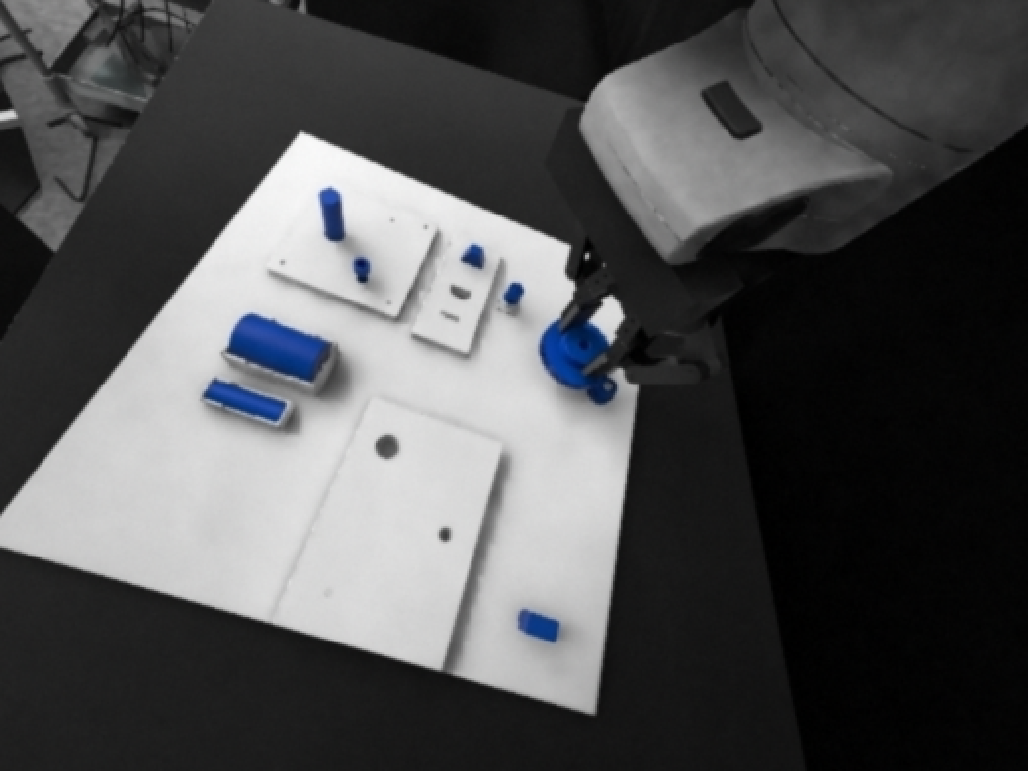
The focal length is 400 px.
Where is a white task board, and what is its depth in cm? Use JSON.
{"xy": [497, 459], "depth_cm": 30.2}
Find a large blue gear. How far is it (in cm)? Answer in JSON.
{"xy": [574, 356], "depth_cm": 31.3}
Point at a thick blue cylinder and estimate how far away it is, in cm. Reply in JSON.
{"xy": [305, 358], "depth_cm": 27.6}
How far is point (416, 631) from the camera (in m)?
0.249
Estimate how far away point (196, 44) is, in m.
0.407
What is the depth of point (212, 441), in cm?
27.2
